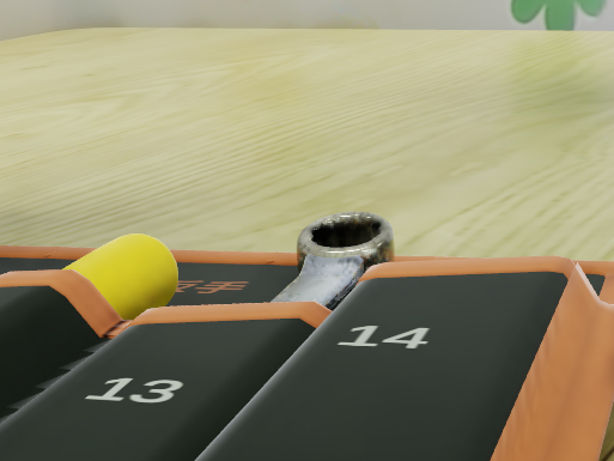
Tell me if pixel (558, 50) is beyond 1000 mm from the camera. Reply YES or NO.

NO

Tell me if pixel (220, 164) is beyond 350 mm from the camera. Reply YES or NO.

YES

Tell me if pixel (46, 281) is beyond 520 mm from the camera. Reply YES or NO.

NO

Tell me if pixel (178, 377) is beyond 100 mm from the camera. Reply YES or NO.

YES

